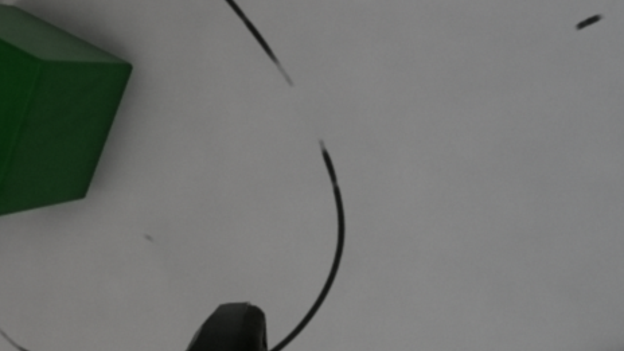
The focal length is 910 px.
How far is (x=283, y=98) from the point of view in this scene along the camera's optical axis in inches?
11.01

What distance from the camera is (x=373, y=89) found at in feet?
0.886

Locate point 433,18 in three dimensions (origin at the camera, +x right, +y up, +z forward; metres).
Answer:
(0.035, 0.045, 0.262)

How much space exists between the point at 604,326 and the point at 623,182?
4.2 centimetres

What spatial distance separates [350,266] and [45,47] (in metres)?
0.109

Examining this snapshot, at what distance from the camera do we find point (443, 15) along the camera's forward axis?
10.28 inches

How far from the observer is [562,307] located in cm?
25.7

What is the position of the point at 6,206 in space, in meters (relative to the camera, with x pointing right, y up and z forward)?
(-0.086, -0.009, 0.264)

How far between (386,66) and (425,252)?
56 mm

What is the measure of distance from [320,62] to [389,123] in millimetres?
28

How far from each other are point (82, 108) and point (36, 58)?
0.030 m

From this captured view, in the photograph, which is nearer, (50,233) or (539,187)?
(539,187)

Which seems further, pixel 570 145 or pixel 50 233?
pixel 50 233

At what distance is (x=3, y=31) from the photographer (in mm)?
263

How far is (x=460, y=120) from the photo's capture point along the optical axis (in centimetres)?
26.2

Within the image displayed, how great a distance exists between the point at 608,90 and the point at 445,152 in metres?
0.049

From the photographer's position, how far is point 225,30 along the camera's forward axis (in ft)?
0.931

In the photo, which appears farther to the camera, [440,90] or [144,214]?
[144,214]

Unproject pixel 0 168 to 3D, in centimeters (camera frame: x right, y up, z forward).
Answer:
(-8.5, 0.2, 25.6)

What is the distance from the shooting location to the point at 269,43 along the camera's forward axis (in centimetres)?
28.0

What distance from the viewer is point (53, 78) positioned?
0.841 feet
